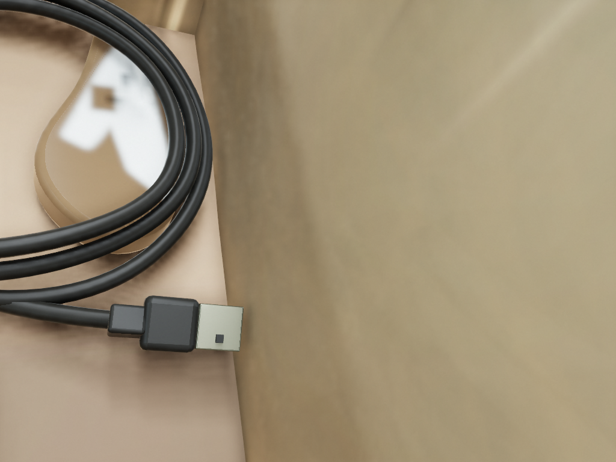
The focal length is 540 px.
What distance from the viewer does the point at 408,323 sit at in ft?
0.28

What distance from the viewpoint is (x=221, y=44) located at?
185 millimetres

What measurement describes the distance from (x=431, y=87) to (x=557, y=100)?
22mm

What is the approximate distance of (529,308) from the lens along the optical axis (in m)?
0.07

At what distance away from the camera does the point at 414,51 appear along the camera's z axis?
0.09 meters

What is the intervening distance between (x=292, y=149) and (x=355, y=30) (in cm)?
3.5

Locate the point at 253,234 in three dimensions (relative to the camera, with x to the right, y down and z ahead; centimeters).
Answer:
(-1.5, 0.1, 14.9)

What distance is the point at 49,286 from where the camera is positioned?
0.482ft

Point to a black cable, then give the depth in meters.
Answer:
(154, 59), 0.173 meters

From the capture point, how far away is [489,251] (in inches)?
2.81

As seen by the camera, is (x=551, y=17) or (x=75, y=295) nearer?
(x=551, y=17)

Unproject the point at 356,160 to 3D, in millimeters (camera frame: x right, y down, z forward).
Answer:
(9, -13, 101)

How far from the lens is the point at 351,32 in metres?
0.10

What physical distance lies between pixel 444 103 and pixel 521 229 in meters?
0.02

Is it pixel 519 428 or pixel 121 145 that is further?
pixel 121 145

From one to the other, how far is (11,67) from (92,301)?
0.09 meters

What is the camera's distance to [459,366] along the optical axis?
7.5 cm

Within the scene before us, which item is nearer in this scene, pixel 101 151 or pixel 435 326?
pixel 435 326
